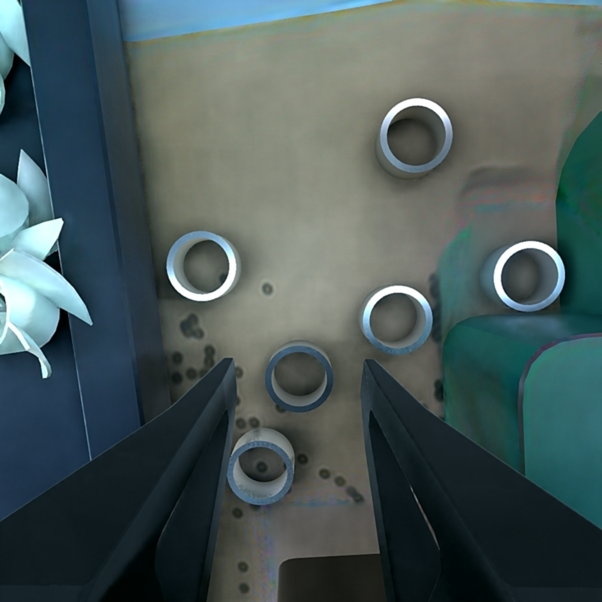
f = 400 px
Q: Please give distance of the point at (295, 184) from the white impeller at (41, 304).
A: 0.088 meters.
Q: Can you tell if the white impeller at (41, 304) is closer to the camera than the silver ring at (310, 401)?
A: Yes.
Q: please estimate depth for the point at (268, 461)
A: 0.152 meters.
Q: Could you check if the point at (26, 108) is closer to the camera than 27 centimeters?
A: Yes.
